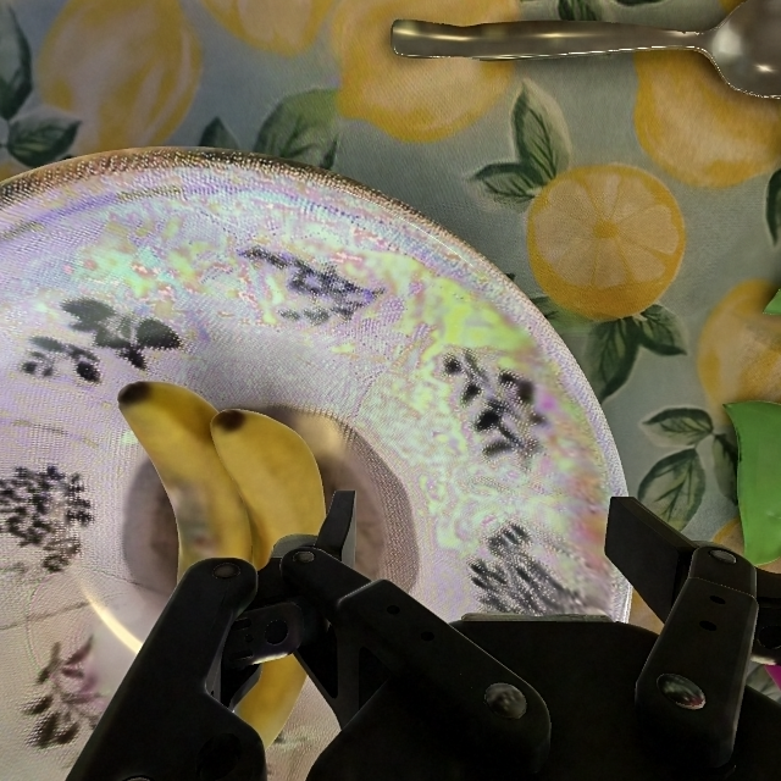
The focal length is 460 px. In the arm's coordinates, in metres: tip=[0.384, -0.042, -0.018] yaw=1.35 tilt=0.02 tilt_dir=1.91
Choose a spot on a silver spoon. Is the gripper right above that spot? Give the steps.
Silver spoon: at (752, 53)
Spot straight below the gripper: (454, 455)
Gap right in the picture: about 0.134 m
Gap up in the picture: about 0.186 m
Picture right, in the arm's axes = (cos(yaw), sin(yaw)) = (cos(1.35), sin(1.35)) = (0.219, 0.976)
Picture up, in the arm's axes = (-sin(yaw), cos(yaw)) = (-0.976, 0.219)
Move = gap right * picture right + gap up * picture up = 0.134 * (0.219, 0.976) + 0.186 * (-0.976, 0.219) = (-0.152, 0.172) m
Target = tip + move = (0.384, -0.042) + (-0.152, 0.172) = (0.232, 0.130) m
Distance to move = sqrt((-0.152)^2 + 0.172^2) = 0.230 m
Lined up (within 0.02 m)? 0.230 >= 0.02, so no
